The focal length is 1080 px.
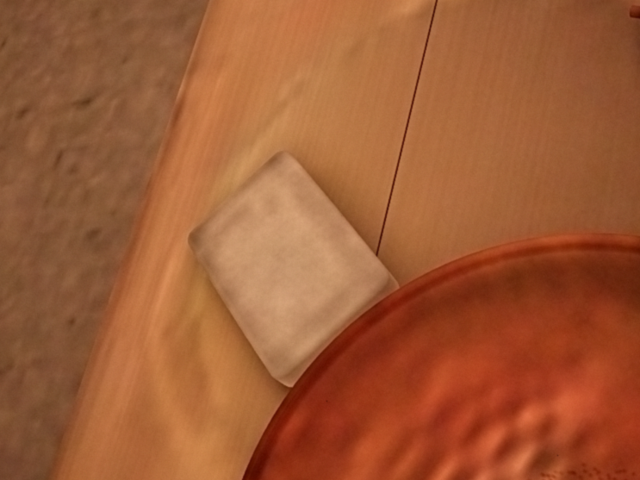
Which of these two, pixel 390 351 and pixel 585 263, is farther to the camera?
pixel 390 351

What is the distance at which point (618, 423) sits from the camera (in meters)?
0.36

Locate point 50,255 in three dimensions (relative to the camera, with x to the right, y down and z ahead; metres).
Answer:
(-0.328, 0.019, 1.306)

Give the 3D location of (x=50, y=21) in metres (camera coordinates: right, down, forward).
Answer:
(-0.391, -0.318, 1.556)

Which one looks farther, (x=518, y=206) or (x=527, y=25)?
(x=527, y=25)

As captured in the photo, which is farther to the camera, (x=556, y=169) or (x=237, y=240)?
(x=237, y=240)

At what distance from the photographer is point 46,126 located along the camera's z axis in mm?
1438

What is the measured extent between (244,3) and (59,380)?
72.3cm

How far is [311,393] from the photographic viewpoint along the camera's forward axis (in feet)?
1.24

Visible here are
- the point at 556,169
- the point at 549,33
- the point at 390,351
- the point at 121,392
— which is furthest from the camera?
the point at 121,392

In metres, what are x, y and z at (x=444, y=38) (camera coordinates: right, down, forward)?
(0.056, -0.091, 0.489)

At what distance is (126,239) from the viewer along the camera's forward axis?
1.25 metres

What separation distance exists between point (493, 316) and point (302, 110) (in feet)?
0.59

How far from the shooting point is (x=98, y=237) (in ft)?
4.18

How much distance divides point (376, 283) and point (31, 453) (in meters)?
0.84

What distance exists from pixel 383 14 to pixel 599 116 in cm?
13.4

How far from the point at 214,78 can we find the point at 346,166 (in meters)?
0.12

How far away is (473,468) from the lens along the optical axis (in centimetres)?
37.4

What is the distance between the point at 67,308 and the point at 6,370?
104 mm

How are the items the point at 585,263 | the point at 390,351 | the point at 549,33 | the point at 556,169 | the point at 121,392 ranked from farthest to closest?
1. the point at 121,392
2. the point at 549,33
3. the point at 556,169
4. the point at 390,351
5. the point at 585,263

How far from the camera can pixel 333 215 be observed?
1.465 ft

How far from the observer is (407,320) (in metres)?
0.38

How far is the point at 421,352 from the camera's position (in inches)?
15.06
